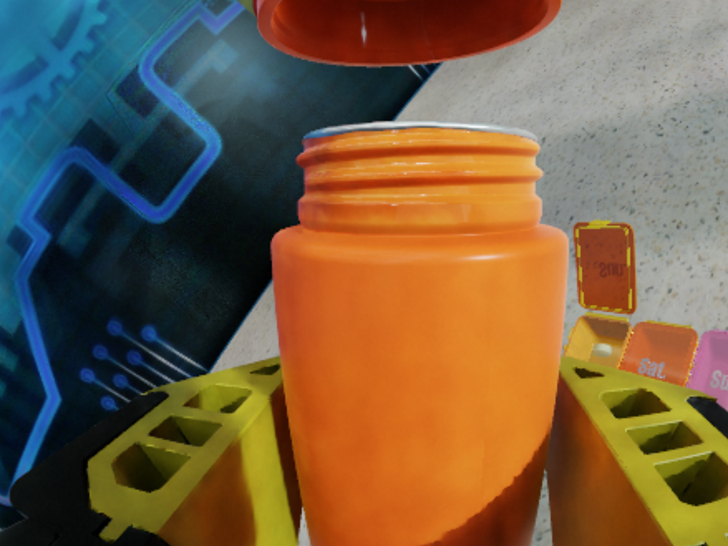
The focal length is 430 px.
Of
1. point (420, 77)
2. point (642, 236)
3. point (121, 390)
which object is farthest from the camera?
point (420, 77)

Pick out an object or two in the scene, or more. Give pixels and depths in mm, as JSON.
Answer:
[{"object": "orange cylindrical pill container", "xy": [431, 249], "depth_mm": 50}]

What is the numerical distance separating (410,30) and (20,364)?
55.8cm

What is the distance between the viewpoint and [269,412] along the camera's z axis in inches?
2.89

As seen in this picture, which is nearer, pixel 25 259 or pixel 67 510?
pixel 67 510

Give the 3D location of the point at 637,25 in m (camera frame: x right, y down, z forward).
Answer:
(0.241, -0.219, 0.279)

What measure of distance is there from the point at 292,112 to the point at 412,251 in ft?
1.653

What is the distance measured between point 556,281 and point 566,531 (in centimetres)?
5.1

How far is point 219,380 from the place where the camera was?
0.081m

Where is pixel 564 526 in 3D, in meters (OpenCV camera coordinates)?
(0.037, 0.050, 0.066)

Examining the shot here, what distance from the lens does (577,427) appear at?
0.065 metres

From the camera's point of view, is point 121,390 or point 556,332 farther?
point 121,390

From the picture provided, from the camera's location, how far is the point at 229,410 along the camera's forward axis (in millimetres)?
84

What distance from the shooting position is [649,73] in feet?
0.787

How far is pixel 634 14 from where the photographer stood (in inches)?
11.47

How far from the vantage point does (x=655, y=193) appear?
192 millimetres

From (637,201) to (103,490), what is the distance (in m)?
0.250

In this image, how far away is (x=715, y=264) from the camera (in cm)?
14.7
